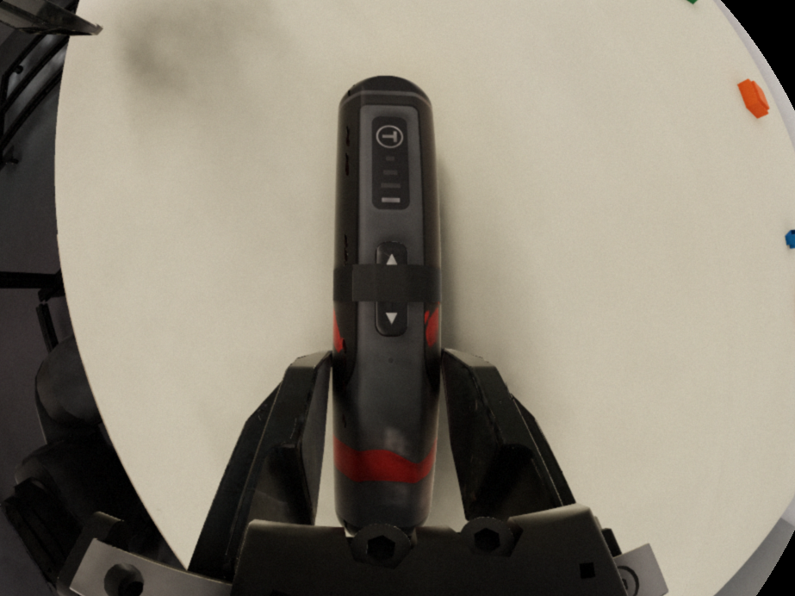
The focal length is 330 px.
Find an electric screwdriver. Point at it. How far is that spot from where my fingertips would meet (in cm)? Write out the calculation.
Where the fingertips would meet: at (385, 356), depth ≈ 10.7 cm
Electric screwdriver: at (369, 354), depth ≈ 8.8 cm
Ahead = object depth − fingertip depth = 8.8 − 10.7 = -1.9 cm
Right of the fingertips ≈ -0.6 cm
Down from the fingertips ≈ -0.3 cm
Straight-line distance = √(ahead² + right² + down²) = √((-1.9)² + (-0.6)² + (-0.3)²) = 2.0 cm
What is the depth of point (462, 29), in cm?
12.4
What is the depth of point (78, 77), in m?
0.13
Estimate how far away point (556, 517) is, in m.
0.03
